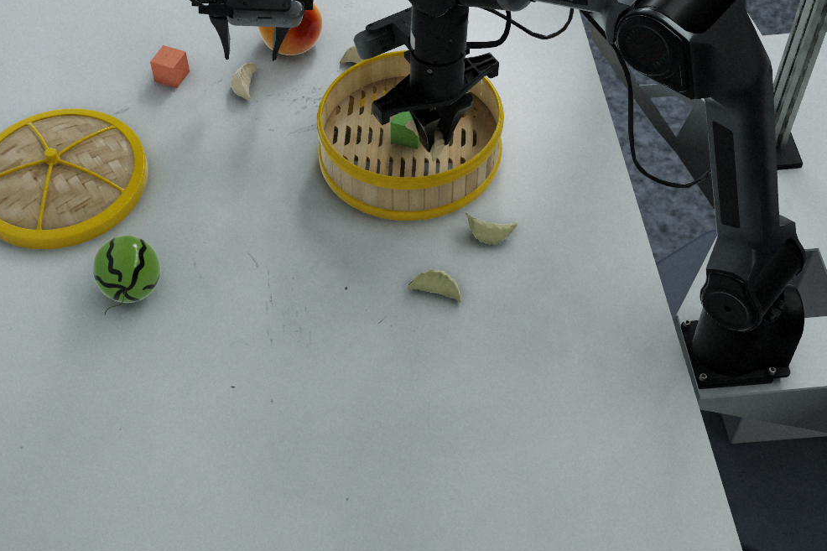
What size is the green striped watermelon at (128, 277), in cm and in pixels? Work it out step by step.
Actual size: about 7.5 cm
Opposite edges: (116, 236), (136, 301)
Apparent size = sqrt((136 - 116)^2 + (301 - 236)^2) = 68 px
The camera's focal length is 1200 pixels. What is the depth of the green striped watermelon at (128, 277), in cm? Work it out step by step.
Depth = focal length * actual size / apparent size = 1200 * 7.5 / 68 = 132.4 cm
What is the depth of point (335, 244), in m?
1.38
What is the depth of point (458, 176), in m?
1.35
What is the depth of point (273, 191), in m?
1.44
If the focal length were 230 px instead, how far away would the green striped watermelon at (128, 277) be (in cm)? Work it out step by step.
Depth = focal length * actual size / apparent size = 230 * 7.5 / 68 = 25.4 cm
